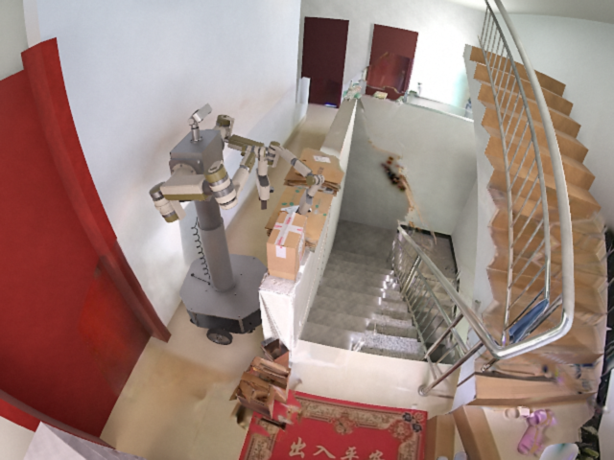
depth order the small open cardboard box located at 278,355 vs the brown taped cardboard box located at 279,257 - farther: The small open cardboard box
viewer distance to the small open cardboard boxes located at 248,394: 1.44 m
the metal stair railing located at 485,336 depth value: 1.21 m
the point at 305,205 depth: 1.60 m
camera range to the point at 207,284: 2.00 m
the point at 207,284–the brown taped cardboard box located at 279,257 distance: 0.89 m
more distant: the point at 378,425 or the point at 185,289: The point at 185,289
